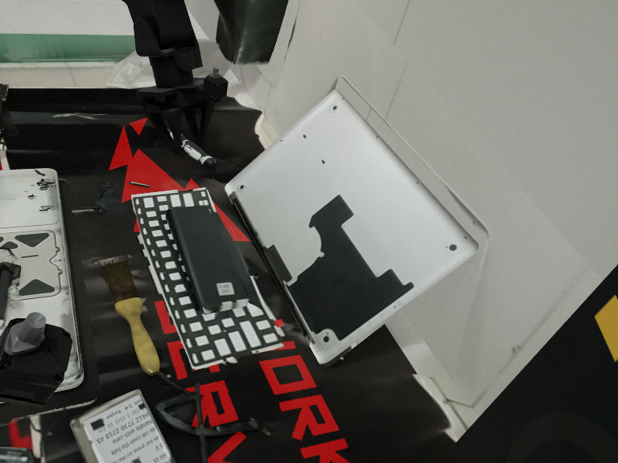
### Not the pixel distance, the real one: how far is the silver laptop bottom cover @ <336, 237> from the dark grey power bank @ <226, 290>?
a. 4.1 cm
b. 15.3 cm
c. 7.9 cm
b

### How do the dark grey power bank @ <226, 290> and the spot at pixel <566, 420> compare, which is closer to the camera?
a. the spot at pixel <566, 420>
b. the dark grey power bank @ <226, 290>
a

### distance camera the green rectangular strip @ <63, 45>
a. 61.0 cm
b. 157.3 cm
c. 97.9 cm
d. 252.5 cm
c

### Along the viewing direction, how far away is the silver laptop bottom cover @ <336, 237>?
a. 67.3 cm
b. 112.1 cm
a

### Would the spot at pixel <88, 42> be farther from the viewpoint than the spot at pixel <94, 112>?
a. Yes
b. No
a

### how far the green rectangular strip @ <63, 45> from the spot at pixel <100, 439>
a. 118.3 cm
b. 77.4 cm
b

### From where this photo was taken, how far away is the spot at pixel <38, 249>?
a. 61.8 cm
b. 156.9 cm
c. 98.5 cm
a

